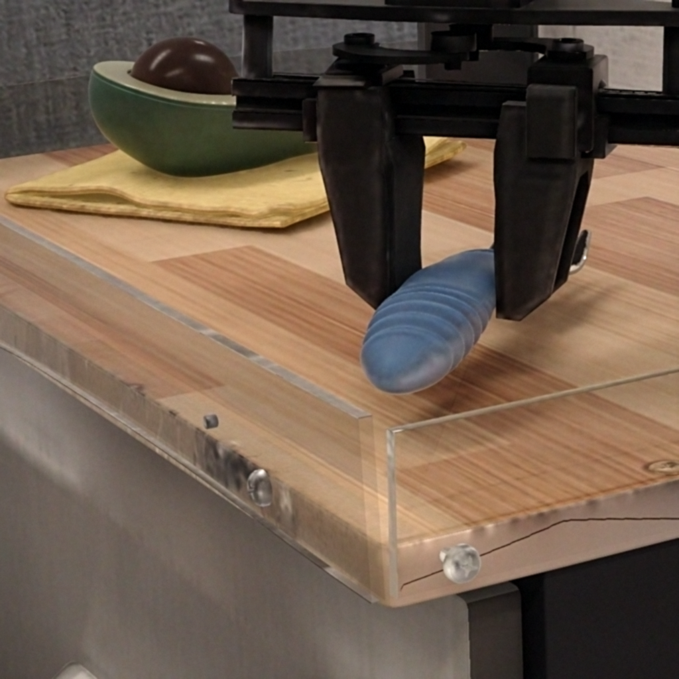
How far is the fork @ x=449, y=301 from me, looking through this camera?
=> ~43.9 centimeters
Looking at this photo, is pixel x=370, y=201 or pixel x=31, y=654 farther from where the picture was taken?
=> pixel x=31, y=654
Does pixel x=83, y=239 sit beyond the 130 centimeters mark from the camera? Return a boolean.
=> false
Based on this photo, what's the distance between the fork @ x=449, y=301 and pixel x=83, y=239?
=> ~20.5 centimeters
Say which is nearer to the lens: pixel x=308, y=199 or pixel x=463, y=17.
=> pixel x=463, y=17
